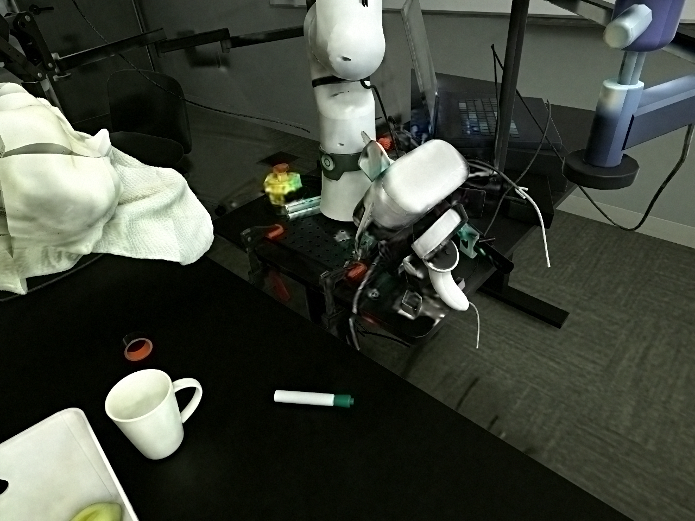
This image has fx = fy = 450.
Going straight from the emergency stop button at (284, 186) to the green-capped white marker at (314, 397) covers 0.542 metres.
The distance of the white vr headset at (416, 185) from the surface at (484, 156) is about 0.452 metres.
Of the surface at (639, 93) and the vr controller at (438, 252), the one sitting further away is the vr controller at (438, 252).
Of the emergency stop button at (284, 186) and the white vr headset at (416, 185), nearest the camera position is the white vr headset.
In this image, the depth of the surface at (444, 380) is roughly 1.594 metres.
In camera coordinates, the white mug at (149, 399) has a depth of 0.638 metres.
